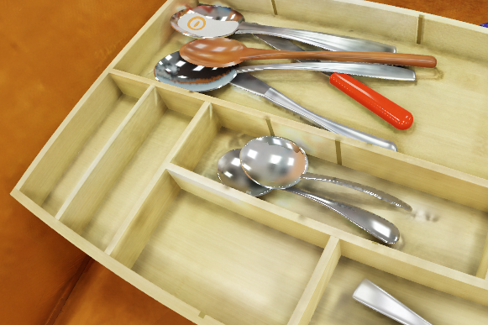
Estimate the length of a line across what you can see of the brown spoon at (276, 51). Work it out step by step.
Physical size: about 19.0 cm
Edges: (179, 51), (388, 52)
Size in pixels = sqrt((388 - 179)^2 + (52 - 51)^2) = 209 px
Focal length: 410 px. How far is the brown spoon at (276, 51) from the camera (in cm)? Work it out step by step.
Depth = focal length * physical size / size in pixels = 410 * 19.0 / 209 = 37.3 cm
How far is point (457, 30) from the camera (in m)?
0.320
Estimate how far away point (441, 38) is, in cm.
33.5
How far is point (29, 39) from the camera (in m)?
0.350
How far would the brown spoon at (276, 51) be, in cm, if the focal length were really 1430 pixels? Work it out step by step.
Depth = focal length * physical size / size in pixels = 1430 * 19.0 / 209 = 130.0 cm
